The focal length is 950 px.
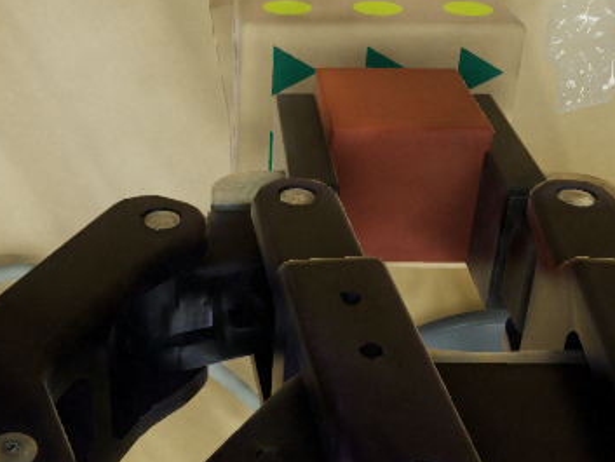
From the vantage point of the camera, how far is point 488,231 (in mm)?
150

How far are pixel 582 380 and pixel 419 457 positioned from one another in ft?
0.096

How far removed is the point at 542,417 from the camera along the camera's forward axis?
0.321 feet

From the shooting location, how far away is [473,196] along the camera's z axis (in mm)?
156

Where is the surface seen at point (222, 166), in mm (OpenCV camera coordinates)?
(-29, -22, 325)

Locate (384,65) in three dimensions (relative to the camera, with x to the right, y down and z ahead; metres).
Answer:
(0.014, -0.031, 0.181)

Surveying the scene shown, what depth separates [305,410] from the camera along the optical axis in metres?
0.096

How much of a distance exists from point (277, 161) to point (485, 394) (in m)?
0.072

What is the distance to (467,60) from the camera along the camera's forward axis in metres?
0.182

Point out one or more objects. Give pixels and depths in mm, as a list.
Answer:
- red cube (412, 142): 150 mm

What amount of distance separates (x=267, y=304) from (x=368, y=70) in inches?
2.22

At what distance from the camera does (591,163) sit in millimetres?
337

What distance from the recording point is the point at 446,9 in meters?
0.186

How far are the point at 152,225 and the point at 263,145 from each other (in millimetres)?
70

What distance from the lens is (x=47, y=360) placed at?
9.6 centimetres
